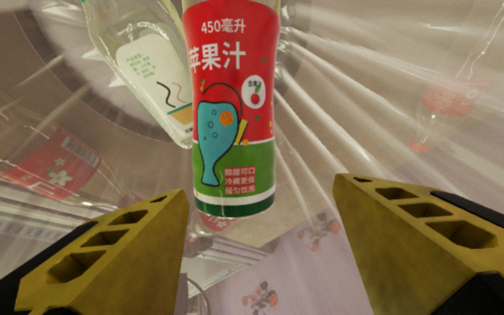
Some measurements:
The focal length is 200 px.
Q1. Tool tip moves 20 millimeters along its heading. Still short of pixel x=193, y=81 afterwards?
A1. yep

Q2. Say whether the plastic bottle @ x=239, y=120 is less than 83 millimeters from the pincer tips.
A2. yep

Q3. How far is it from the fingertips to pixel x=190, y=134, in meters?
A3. 0.102 meters

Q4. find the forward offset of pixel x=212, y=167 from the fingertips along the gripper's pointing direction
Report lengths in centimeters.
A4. 2.4 centimeters

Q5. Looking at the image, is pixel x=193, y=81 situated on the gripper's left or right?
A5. left

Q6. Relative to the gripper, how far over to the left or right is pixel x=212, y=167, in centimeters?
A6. left: 2.7 centimeters

